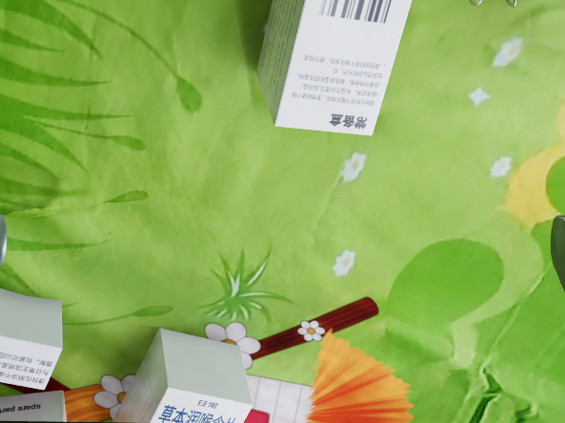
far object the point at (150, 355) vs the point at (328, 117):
the point at (150, 355)
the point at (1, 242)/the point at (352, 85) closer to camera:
the point at (1, 242)
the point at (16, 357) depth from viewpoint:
43.5 centimeters
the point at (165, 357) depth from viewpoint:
46.8 centimeters
